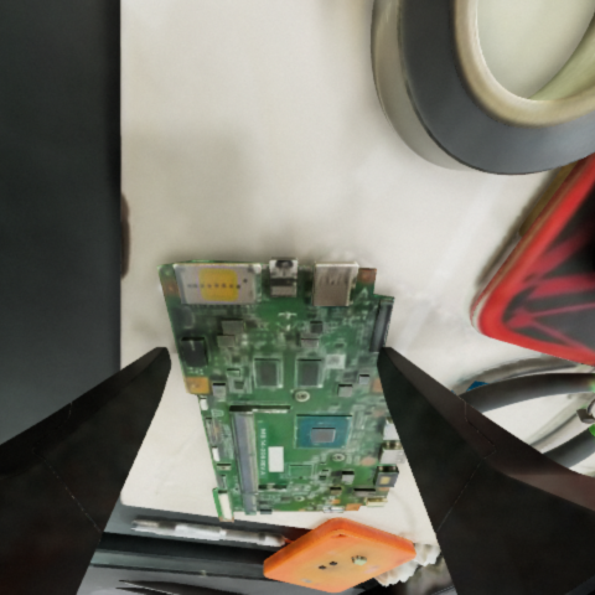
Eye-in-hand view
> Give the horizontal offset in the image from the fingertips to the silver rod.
Left 0.078 m.
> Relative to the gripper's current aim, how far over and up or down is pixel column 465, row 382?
Right 0.089 m, down 0.020 m.
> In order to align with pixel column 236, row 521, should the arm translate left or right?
Left.
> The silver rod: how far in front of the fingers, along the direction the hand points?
0.008 m.
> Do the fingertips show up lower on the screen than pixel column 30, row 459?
No.
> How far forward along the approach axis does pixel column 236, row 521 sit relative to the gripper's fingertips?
0.015 m.
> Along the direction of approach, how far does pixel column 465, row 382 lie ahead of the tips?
0.005 m.
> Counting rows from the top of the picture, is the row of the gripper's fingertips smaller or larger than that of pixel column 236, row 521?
Smaller.
